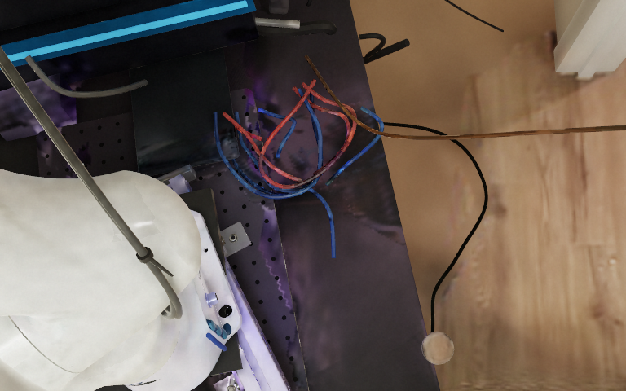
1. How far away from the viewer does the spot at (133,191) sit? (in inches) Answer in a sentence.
Seen from the camera, the spot at (133,191) lies at a depth of 18.5 inches.
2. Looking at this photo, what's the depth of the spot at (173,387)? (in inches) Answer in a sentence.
The spot at (173,387) sits 30.3 inches from the camera.
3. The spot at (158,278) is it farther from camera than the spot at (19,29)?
no
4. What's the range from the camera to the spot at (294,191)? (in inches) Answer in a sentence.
The range from the camera to the spot at (294,191) is 35.3 inches.
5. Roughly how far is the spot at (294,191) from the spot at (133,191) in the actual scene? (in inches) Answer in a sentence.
Measured in 3D, the distance from the spot at (294,191) to the spot at (133,191) is 17.2 inches.
